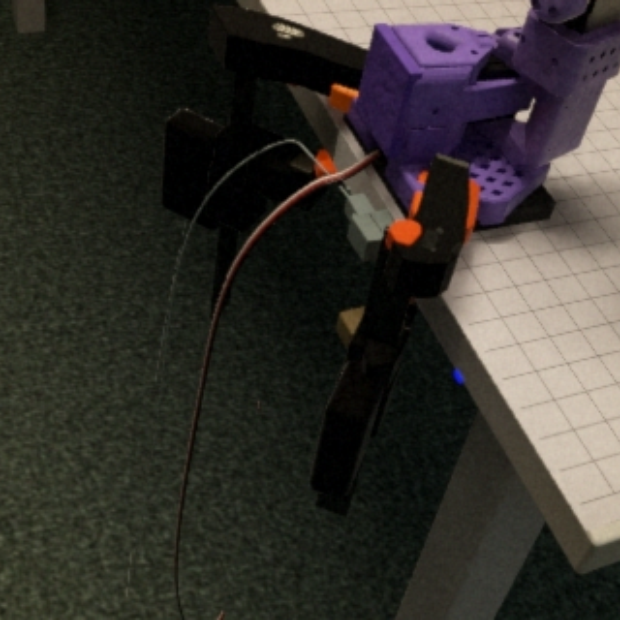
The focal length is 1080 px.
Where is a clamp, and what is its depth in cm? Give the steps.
Location: (380, 332)
Edges: (310, 488), (457, 161)
Apparent size = √((457 − 310)² + (488 − 161)²) = 359 px
Actual size ≈ 18.1 cm
Depth = focal length × actual size ÷ apparent size = 1080 × 18.1 ÷ 359 = 54.5 cm
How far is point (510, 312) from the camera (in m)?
0.515
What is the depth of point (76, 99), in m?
1.705
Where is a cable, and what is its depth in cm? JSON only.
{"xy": [314, 186], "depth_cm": 56.1}
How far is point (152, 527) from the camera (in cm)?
121.9
